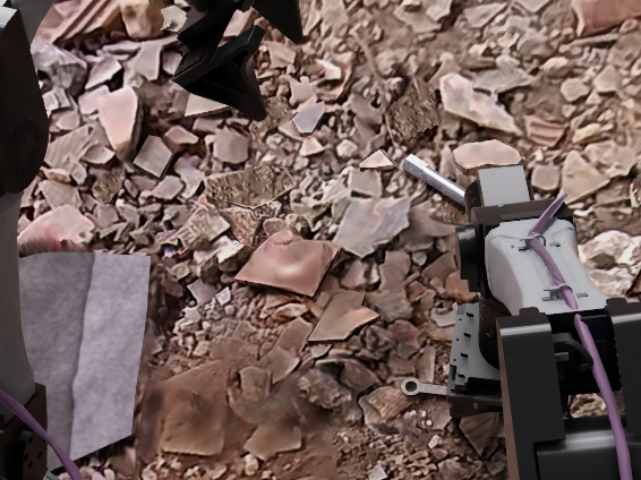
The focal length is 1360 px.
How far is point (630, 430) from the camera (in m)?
0.777
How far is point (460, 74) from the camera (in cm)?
144.3
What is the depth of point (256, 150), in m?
1.422
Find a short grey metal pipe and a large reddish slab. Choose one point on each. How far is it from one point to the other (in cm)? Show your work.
Short grey metal pipe: pixel (439, 179), depth ≈ 135.6 cm
Large reddish slab: pixel (297, 274), depth ≈ 131.6 cm
Difference across the image ≈ 17.3 cm
Depth difference = 135.6 - 131.6 = 4.0 cm
Total distance = √(difference across the image² + depth difference²) = √(17.3² + 4.0²) = 17.8 cm
